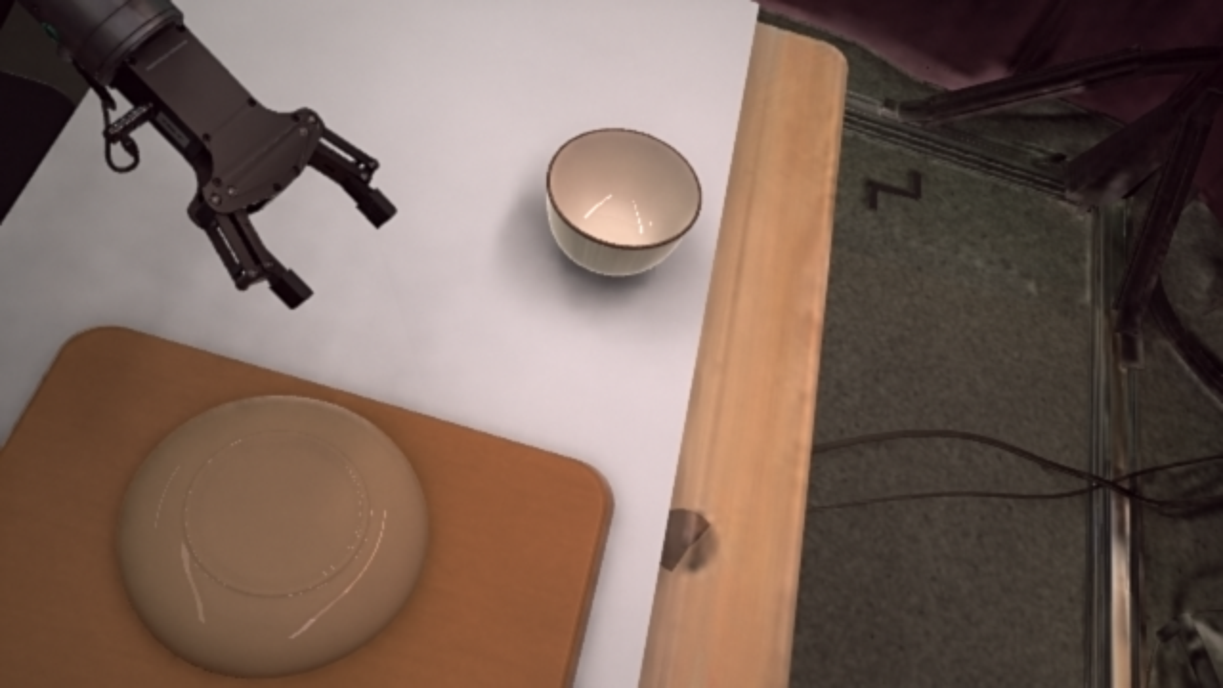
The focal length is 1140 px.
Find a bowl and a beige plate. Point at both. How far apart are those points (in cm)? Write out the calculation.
Bowl: at (616, 207), depth ≈ 89.3 cm
Beige plate: at (329, 539), depth ≈ 66.6 cm
Offset across the image ≈ 27.8 cm
Depth offset = 89.3 - 66.6 = 22.7 cm
Distance = sqrt(offset across the image^2 + depth offset^2) = sqrt(27.8^2 + 22.7^2) = 35.9 cm
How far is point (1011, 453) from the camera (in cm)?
167.9
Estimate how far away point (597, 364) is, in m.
0.82
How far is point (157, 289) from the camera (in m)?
0.78
